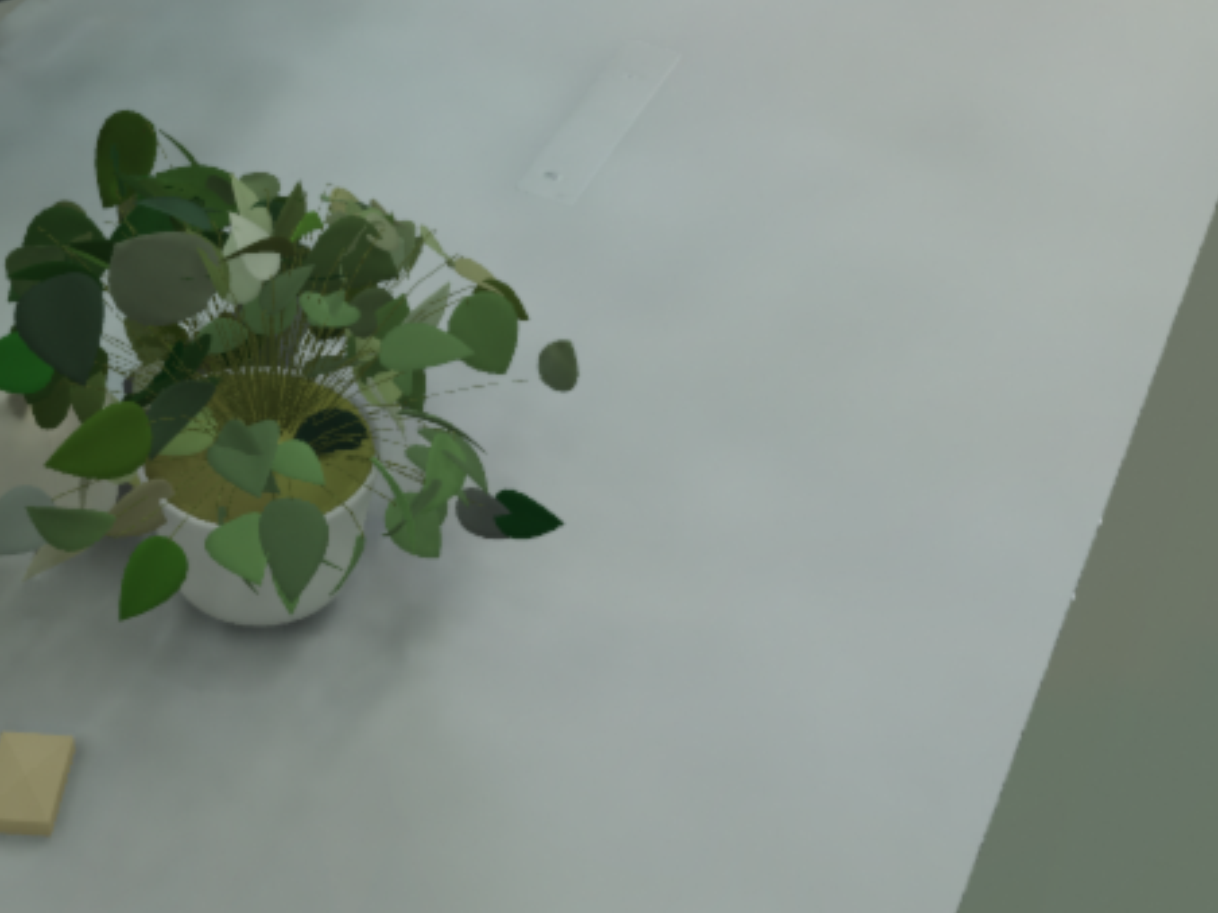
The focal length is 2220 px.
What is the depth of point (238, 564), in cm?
146.7
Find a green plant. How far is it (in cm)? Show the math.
Position in the image: (198, 429)
Opposite edges: (13, 324), (559, 525)
Size in pixels = √((559 - 13)² + (525 - 324)²) = 582 px
Physical size ≈ 41.2 cm
Distance = focal length × physical size / size in pixels = 2220 × 41.2 / 582 = 157.2 cm
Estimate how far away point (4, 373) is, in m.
1.516
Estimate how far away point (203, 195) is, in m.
1.666
